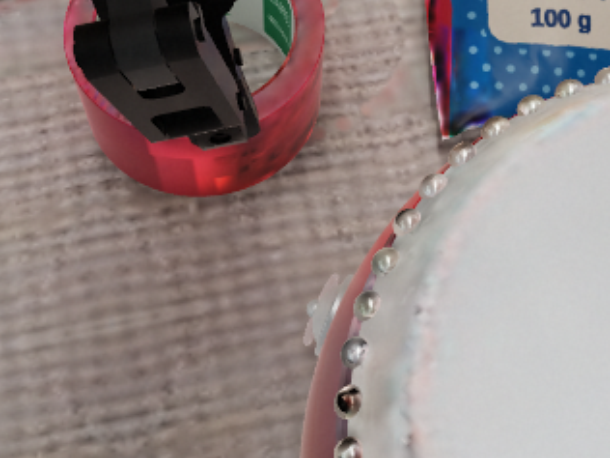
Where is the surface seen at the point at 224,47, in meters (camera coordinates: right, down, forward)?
(-0.021, -0.047, 0.247)

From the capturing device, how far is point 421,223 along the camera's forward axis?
10.20 inches

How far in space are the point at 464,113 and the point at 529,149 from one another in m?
0.142

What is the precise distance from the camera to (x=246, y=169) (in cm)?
38.8

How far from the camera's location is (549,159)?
10.13 inches

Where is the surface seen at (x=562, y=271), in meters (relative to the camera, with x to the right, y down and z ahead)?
(0.067, 0.011, 0.244)

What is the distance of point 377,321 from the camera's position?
9.77 inches

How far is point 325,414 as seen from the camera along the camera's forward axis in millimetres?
254

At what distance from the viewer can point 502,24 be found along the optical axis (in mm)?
405

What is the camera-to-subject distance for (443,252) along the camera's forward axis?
0.805 ft

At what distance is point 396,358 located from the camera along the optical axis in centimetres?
23.7

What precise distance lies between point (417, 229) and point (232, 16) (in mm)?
212

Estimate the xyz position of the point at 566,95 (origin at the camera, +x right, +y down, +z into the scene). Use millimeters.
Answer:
(78, -40, 280)

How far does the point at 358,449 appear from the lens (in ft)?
0.763
